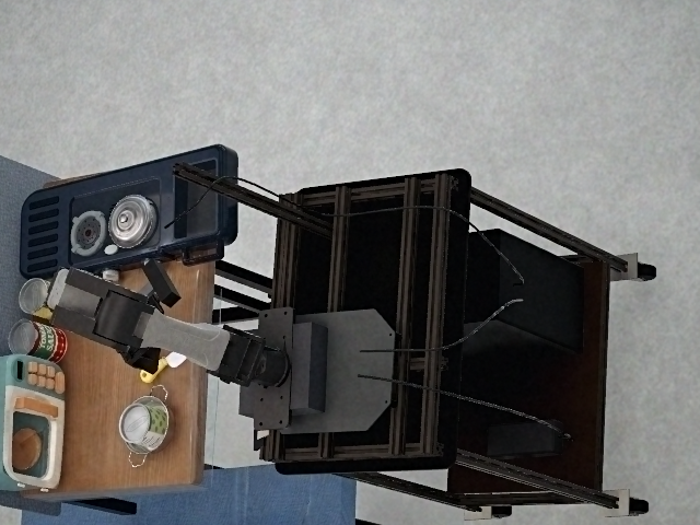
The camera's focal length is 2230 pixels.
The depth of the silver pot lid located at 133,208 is 3.8m.
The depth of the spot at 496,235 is 3.8m.
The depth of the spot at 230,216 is 3.7m.
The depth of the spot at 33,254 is 3.9m.
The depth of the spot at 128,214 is 3.8m.
